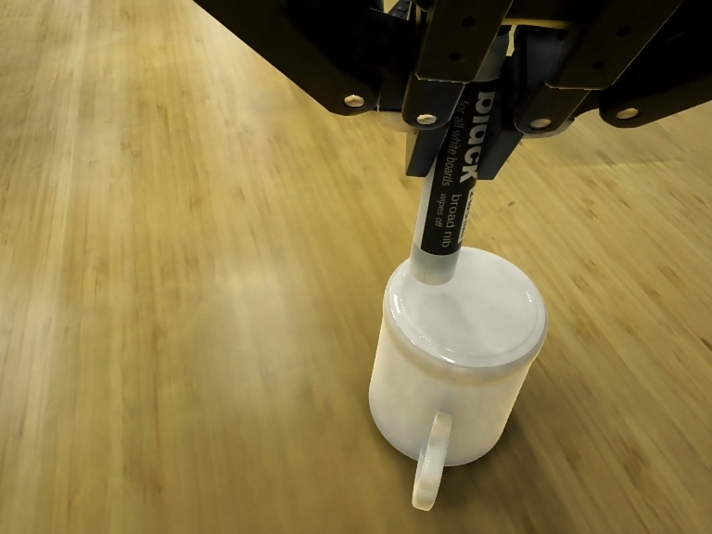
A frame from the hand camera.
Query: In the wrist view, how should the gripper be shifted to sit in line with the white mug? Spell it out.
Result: Left one centimetre and down seven centimetres.
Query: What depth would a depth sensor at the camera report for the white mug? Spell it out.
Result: Nineteen centimetres.
